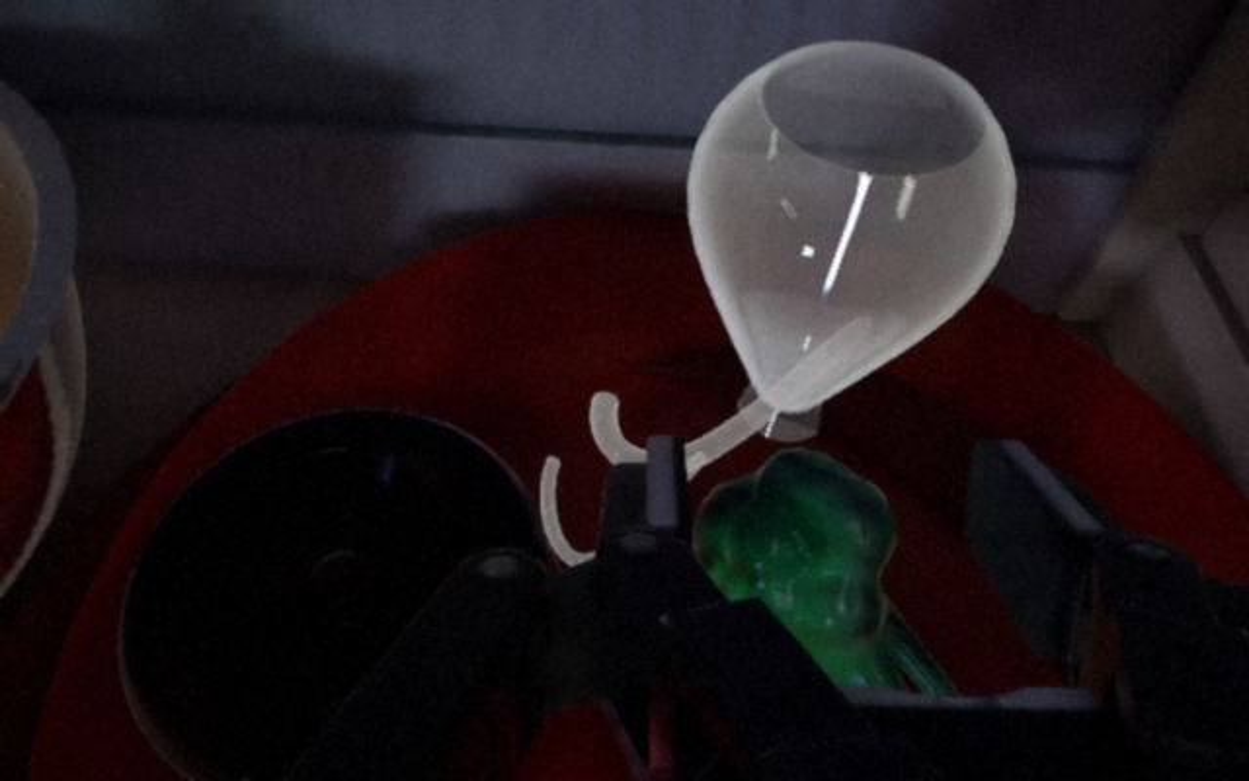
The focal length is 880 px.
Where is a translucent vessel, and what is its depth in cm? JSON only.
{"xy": [814, 245], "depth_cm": 15.1}
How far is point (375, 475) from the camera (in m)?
0.165
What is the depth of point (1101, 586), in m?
0.110
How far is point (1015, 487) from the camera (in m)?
0.141
